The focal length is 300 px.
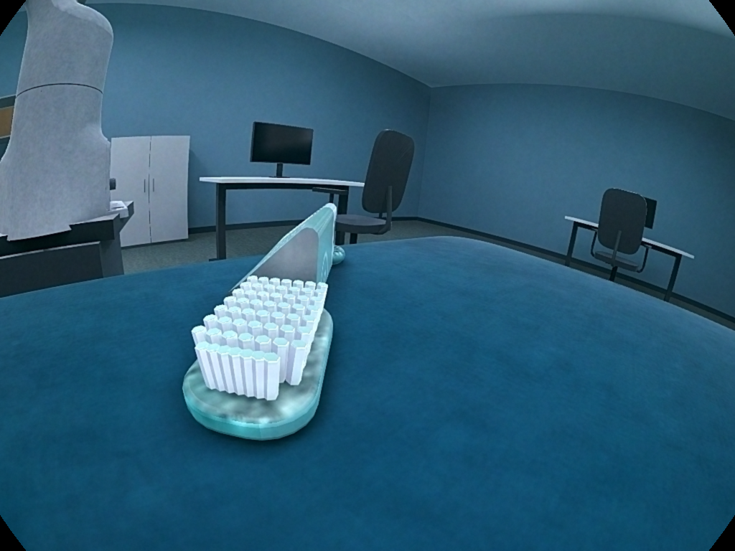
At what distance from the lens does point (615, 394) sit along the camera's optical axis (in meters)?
0.076

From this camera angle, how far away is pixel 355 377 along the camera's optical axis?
0.085 m

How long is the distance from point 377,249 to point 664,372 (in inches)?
8.41

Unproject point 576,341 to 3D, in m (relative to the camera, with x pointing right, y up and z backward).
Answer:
(0.096, -0.031, -0.114)

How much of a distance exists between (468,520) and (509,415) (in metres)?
0.037

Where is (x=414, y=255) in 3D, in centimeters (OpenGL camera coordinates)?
(3.7, 1.6, -23.5)

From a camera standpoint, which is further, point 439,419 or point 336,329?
point 336,329

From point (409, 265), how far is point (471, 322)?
0.085 m

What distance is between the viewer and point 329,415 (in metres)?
0.069

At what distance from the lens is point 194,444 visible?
52mm

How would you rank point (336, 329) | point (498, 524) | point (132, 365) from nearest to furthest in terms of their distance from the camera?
point (498, 524)
point (132, 365)
point (336, 329)

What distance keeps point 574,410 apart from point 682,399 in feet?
0.209

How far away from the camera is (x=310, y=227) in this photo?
0.365ft

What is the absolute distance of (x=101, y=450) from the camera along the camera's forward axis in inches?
1.59

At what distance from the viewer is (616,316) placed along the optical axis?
14.7cm

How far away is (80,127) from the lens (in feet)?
0.551

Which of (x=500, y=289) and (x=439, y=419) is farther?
(x=500, y=289)

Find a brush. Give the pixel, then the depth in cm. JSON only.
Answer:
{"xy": [260, 346], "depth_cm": 6.2}
